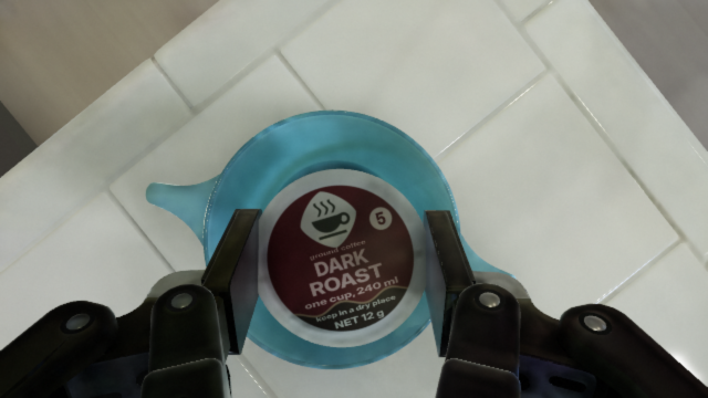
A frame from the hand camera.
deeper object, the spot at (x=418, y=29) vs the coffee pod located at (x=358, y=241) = The spot at (x=418, y=29).
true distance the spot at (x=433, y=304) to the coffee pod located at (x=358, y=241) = 0.03 meters.
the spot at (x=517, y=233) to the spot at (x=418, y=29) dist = 0.12 meters.
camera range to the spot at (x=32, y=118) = 1.16 meters.
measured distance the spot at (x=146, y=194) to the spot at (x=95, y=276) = 0.09 meters.
